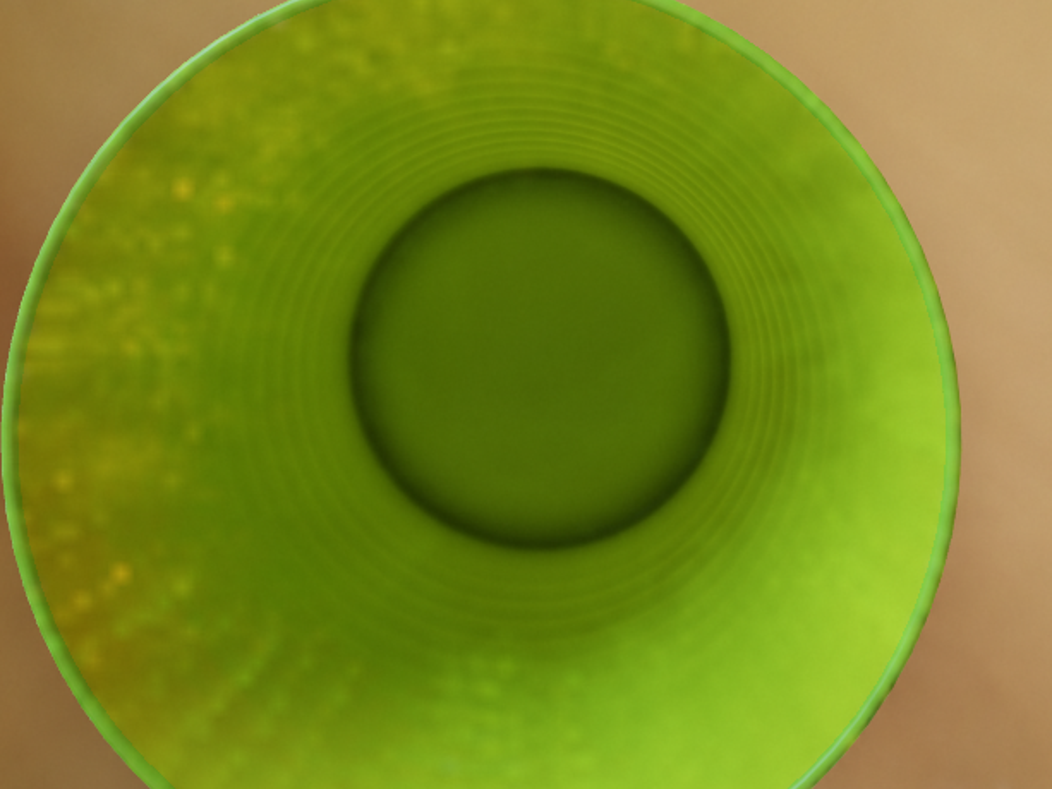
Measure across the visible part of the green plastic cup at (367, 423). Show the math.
Physical span ≈ 7.8 cm
Edges: (2, 423), (960, 423)
Span in the image = 960 - 2 = 958 px
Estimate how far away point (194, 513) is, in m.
0.141
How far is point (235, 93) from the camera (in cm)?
12.3
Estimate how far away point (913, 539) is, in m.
0.119
